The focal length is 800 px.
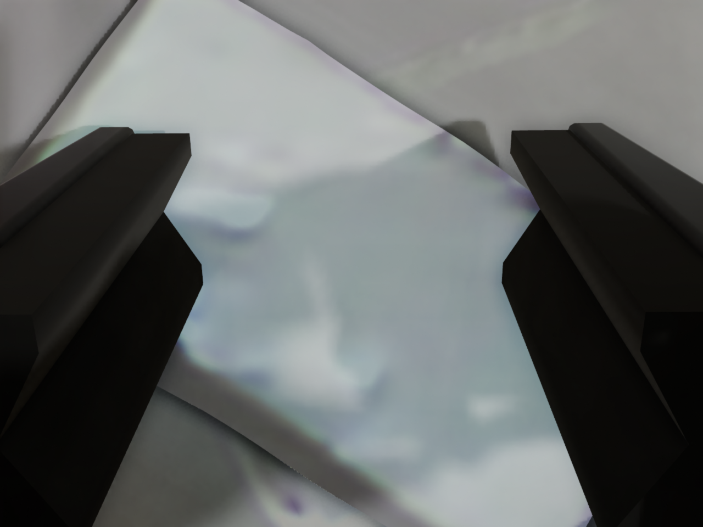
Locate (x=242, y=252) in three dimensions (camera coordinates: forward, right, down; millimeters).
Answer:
(113, -15, -2)

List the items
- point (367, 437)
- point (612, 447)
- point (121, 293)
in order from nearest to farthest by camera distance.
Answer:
point (612, 447)
point (121, 293)
point (367, 437)

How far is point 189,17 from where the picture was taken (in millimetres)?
122

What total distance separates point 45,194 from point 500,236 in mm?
62

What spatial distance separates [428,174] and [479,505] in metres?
0.046

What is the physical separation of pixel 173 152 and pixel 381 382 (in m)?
0.041

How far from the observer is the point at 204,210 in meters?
0.115

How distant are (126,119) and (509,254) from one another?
0.059m

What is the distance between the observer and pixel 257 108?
11.8 cm

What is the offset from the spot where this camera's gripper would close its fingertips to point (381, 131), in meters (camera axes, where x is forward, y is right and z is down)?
(0.008, 0.004, -0.012)

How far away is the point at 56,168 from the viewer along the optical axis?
8.5cm

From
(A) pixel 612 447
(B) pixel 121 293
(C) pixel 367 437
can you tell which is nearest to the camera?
(A) pixel 612 447

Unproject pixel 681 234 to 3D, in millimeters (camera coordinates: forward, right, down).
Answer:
(67, 28, -2)

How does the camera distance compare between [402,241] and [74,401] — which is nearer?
[74,401]

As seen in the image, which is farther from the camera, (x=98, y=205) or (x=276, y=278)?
(x=276, y=278)

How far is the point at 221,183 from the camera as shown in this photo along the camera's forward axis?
0.116 meters

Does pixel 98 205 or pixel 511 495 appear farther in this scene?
pixel 511 495

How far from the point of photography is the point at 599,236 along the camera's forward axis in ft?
0.221

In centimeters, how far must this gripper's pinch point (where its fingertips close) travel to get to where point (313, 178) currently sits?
1.0

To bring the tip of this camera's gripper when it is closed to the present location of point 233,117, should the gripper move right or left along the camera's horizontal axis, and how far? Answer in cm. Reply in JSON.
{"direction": "left", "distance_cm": 1.7}

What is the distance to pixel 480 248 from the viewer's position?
0.113 meters

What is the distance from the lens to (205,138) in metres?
0.117

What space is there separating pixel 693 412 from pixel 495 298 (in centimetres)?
5.5

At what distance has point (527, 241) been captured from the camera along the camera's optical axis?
0.348ft

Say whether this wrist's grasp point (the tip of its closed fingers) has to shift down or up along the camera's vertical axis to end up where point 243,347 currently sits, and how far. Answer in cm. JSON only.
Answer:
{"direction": "down", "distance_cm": 1.9}

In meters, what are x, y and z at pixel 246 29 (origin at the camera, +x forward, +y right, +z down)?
(0.121, -0.016, -0.035)
